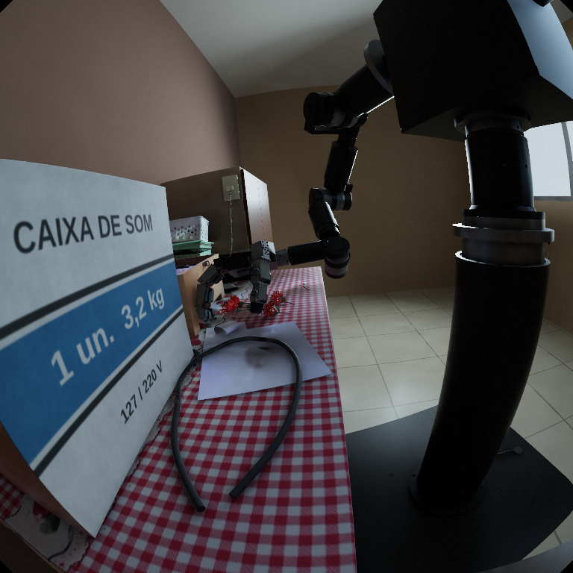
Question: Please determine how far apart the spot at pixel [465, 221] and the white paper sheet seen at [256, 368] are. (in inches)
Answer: Somewhere around 15.8 in.

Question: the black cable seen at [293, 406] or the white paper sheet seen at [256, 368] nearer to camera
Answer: The closer one is the black cable.

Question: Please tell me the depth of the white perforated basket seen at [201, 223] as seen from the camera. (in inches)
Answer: I'd estimate 36.3 in.

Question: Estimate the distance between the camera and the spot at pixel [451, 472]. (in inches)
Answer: 14.1 in.

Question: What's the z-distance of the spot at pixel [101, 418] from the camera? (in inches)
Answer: It's about 8.3 in away.

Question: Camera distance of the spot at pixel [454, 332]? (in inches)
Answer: Roughly 14.1 in from the viewpoint.

